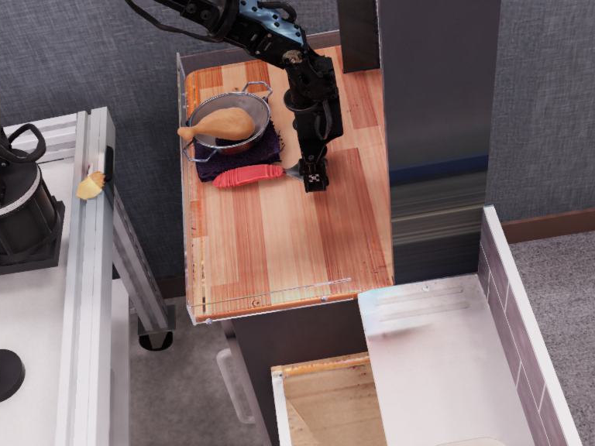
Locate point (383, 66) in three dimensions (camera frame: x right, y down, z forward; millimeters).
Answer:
(63, -115, 594)

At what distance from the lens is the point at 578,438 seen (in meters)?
0.575

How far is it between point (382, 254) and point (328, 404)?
0.170 m

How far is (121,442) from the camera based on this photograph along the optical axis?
1123mm

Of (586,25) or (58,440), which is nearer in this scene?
(58,440)

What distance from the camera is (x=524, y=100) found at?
1250 mm

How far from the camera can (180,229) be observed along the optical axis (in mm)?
1382

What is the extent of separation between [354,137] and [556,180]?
0.592m

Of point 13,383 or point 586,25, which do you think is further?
point 586,25

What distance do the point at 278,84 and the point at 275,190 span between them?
0.184 m

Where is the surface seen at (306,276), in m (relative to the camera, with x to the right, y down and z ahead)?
(0.009, 0.054, 0.817)

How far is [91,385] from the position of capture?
77.5 centimetres

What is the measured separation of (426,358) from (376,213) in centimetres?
18.2

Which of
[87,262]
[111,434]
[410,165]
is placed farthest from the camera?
[111,434]

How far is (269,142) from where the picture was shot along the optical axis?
93.3cm

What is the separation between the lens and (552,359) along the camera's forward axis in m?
1.338

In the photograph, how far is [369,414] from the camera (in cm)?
83.9

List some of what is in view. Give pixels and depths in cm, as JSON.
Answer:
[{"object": "silver metal container", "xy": [239, 98], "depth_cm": 95.6}, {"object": "chicken", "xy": [224, 126], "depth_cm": 91.5}, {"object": "spoon", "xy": [260, 171], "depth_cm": 89.8}]
